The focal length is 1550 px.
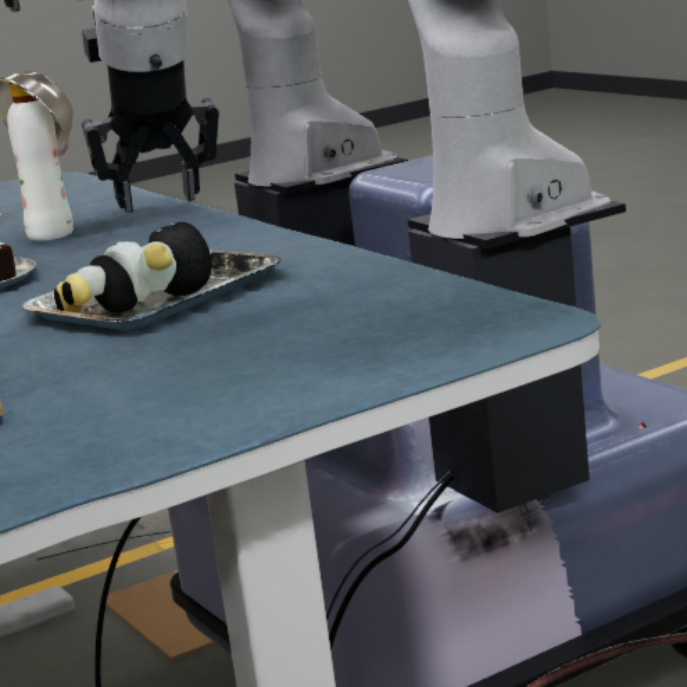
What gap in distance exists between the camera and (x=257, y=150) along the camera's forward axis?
2241 mm

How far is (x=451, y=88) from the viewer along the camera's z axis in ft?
5.792

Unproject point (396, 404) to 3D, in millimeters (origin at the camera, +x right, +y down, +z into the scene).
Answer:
(45, 52, 1320)

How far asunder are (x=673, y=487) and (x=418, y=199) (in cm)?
51.4

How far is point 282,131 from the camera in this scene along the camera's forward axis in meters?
2.209

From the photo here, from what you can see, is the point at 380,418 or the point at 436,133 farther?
the point at 436,133

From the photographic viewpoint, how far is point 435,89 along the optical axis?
5.856 ft

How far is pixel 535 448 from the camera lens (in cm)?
188.0

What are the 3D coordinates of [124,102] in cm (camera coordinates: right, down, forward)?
(-21.5, -23.6, 151.7)

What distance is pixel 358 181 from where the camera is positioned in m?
2.100

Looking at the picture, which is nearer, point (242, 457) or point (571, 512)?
point (242, 457)

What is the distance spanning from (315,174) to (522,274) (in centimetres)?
50.4

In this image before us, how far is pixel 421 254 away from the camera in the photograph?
1.879 metres

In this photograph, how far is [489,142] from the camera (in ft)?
5.826

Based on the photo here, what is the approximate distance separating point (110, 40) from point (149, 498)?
0.495 m

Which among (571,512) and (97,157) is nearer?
(97,157)

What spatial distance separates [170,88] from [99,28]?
3.47 inches
